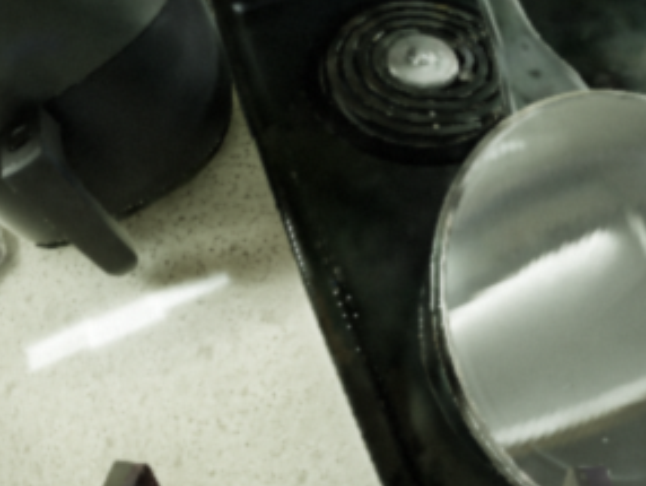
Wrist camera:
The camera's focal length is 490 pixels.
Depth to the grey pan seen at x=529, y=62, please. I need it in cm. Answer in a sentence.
The grey pan seen at x=529, y=62 sits 27.6cm from the camera.
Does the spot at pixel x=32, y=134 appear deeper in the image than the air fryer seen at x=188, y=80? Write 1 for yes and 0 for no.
0
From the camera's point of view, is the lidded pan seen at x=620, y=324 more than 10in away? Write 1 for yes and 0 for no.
0
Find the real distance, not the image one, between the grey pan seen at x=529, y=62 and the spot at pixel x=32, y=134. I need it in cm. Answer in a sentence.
The grey pan seen at x=529, y=62 and the spot at pixel x=32, y=134 are 31.0cm apart.
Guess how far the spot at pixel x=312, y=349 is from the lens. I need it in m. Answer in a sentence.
The range from the camera to the spot at pixel x=312, y=349 is 0.353m.
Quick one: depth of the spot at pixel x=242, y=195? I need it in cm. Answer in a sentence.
The z-distance from the camera to the spot at pixel x=242, y=195 is 40.8cm.
